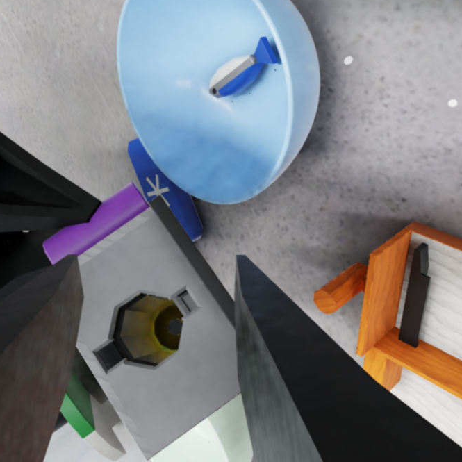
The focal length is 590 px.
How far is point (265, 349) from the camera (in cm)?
7.2
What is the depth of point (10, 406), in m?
0.072
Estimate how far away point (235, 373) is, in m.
0.152
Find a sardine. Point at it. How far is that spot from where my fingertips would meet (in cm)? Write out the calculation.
Where the fingertips would meet: at (156, 269), depth ≈ 10.1 cm
Sardine: at (247, 67), depth ≈ 31.8 cm
Ahead = object depth − fingertip depth = 31.8 − 10.1 = 21.7 cm
Right of the fingertips ≈ 3.2 cm
Down from the fingertips ≈ -8.2 cm
Distance = √(ahead² + right² + down²) = √(21.7² + 3.2² + (-8.2)²) = 23.4 cm
